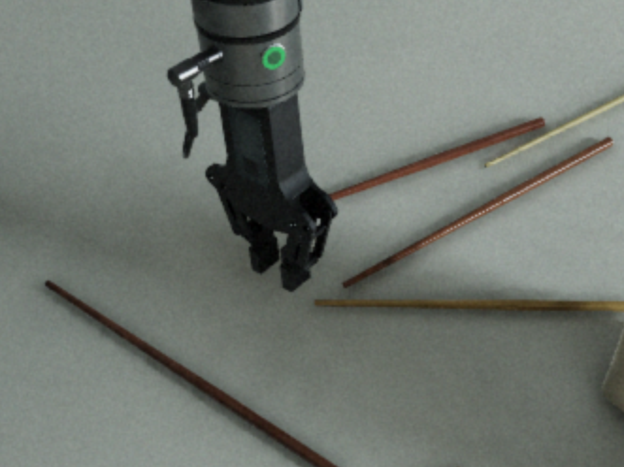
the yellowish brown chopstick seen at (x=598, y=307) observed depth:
0.760m
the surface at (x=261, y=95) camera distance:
0.618m
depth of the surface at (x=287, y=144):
0.655m
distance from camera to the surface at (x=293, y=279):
0.723m
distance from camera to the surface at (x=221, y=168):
0.698m
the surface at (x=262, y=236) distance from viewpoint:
0.728m
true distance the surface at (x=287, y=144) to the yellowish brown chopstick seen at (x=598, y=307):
0.256m
